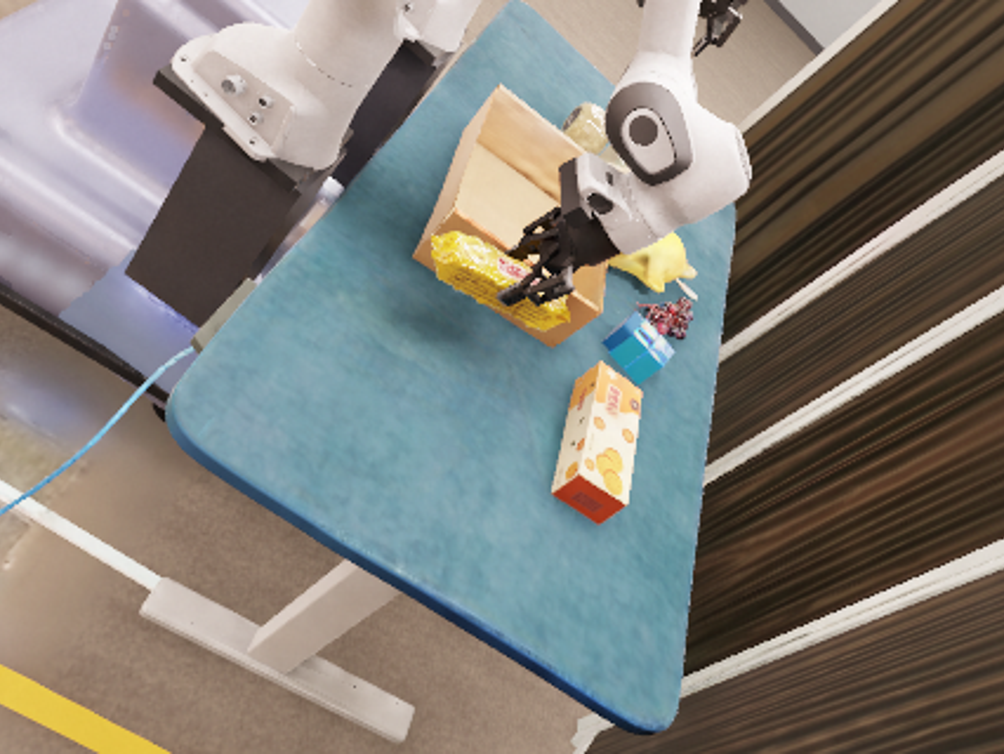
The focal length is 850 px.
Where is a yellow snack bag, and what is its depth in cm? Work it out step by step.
Pixel: (460, 267)
Opposite edges: (485, 303), (511, 259)
Size in the image = sqrt((511 - 485)**2 + (303 - 259)**2) = 51 px
Physical size ~ 6.6 cm
Depth = focal length * physical size / size in the image = 850 * 6.6 / 51 = 110.0 cm
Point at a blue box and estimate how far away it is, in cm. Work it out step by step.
Pixel: (642, 356)
Opposite edges: (617, 327), (659, 369)
Size in the image = sqrt((659 - 617)**2 + (369 - 327)**2) = 59 px
Physical size ~ 9.6 cm
Depth = focal length * physical size / size in the image = 850 * 9.6 / 59 = 138.3 cm
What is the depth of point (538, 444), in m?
1.168
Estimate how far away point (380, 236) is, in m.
1.174
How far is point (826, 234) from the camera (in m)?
2.174
